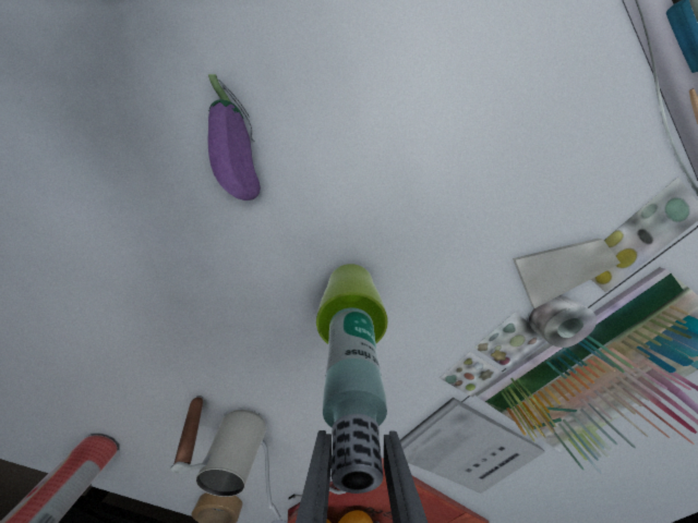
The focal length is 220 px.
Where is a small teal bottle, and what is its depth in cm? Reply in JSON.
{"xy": [344, 397], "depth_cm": 13.3}
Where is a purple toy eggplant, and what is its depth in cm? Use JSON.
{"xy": [227, 161], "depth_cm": 21.2}
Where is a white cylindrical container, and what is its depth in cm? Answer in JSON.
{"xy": [233, 442], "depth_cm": 35.0}
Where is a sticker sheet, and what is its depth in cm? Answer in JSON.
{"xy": [660, 219], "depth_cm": 27.3}
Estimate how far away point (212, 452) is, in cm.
34.0
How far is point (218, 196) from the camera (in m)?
0.264
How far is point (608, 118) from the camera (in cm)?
23.6
